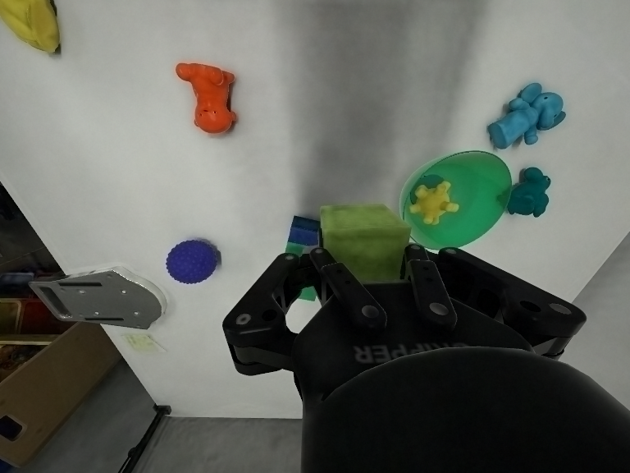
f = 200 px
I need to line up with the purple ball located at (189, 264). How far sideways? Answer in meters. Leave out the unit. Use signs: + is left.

0.257

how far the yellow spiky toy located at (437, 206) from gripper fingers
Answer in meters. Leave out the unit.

0.223

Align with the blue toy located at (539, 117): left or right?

right

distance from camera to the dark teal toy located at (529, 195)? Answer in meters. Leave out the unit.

0.315

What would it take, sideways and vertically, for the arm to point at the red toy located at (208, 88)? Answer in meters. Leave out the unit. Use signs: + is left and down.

(0.173, -0.139)

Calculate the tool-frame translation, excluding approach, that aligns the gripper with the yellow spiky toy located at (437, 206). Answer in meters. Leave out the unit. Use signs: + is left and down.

(-0.164, 0.019)

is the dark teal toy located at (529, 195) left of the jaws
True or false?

false

